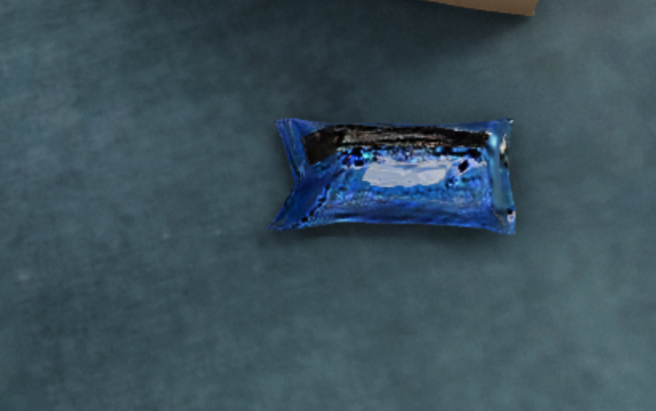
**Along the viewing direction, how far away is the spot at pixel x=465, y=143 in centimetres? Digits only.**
45.1

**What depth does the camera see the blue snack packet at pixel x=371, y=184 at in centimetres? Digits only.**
45.3

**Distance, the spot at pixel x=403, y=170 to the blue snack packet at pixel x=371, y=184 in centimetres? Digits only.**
1.7

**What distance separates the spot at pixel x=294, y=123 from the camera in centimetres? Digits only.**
48.3

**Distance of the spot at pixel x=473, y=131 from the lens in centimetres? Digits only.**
45.5

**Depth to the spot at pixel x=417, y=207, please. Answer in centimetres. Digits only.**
45.5

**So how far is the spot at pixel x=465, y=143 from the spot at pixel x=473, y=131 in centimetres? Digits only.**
0.8

